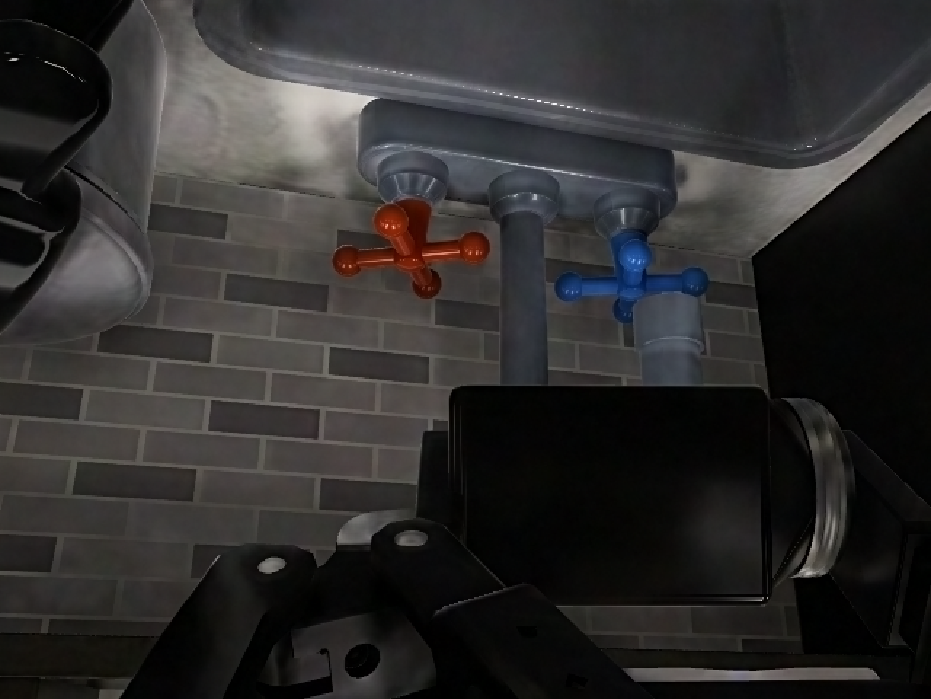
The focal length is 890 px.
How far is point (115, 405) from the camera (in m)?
0.342
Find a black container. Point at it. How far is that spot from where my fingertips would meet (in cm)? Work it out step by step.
Where the fingertips would meet: pixel (629, 467), depth ≈ 17.3 cm
Black container: pixel (565, 527), depth ≈ 13.9 cm
Forward = object depth - fingertip depth = 13.9 - 17.3 = -3.4 cm
Right of the fingertips ≈ -1.6 cm
Down from the fingertips ≈ 0.5 cm
Straight-line distance = √(forward² + right² + down²) = √((-3.4)² + (-1.6)² + 0.5²) = 3.8 cm
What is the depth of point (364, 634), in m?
0.117
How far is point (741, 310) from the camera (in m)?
0.439
